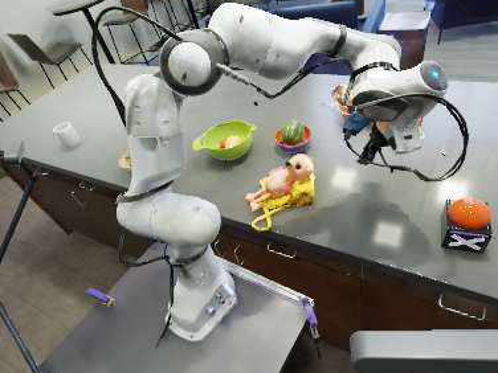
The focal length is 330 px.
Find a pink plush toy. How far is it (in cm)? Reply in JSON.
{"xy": [286, 179], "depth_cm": 100.2}
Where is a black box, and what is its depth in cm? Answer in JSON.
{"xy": [466, 225], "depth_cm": 76.9}
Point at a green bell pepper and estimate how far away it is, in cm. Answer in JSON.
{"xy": [292, 128], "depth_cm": 117.8}
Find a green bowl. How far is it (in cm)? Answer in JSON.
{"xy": [221, 130], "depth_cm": 131.8}
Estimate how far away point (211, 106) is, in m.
1.602
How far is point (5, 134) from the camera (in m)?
1.868
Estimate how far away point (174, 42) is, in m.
0.524
